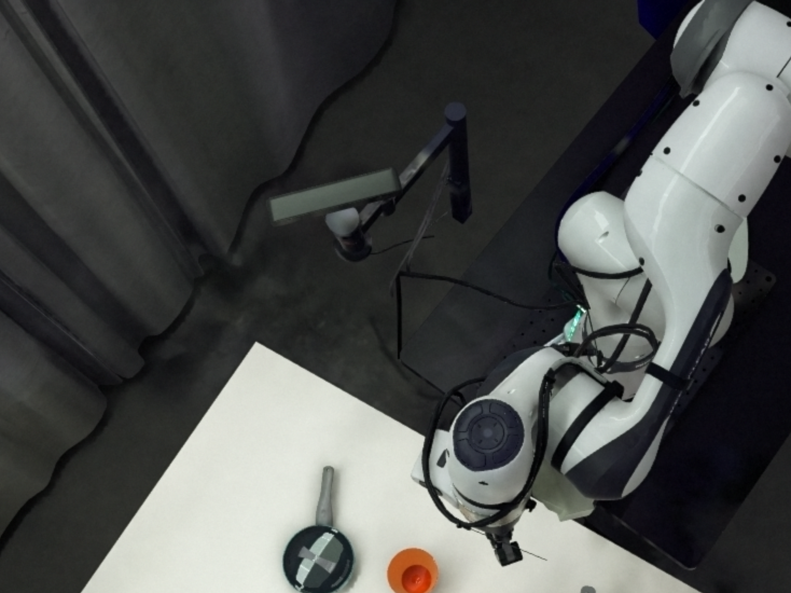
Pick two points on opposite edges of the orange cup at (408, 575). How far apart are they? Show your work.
Actual span ≈ 7.9 cm
Edges: (389, 585), (435, 562)
Apparent span = √((435 − 389)² + (585 − 562)²) = 51 px
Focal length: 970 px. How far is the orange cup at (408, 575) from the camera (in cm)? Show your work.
Depth = focal length × actual span ÷ apparent span = 970 × 7.9 ÷ 51 = 150.3 cm
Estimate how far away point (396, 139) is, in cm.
267.4
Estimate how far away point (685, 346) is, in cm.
91.4
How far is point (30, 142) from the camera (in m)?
1.68
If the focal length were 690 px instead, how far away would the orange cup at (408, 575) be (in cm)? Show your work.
Depth = focal length × actual span ÷ apparent span = 690 × 7.9 ÷ 51 = 106.9 cm
